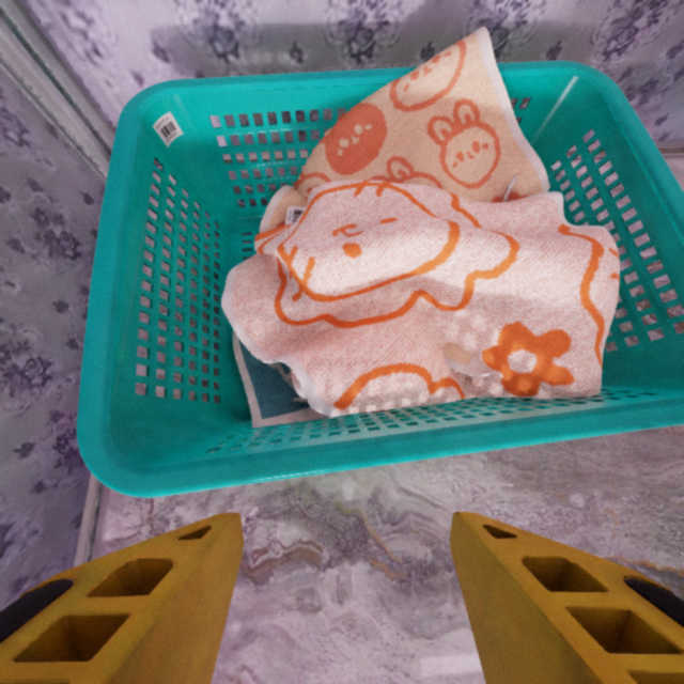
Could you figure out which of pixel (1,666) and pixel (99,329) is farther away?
Probably pixel (99,329).
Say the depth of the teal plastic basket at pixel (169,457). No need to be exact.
Somewhere near 15 centimeters.
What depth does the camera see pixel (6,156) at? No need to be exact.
Close to 22 centimeters.
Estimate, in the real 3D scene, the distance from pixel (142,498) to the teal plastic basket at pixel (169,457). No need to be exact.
Just about 12 centimeters.
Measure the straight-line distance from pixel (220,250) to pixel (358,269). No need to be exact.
That's roughly 16 centimeters.
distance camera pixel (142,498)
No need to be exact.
Looks like 22 centimeters.
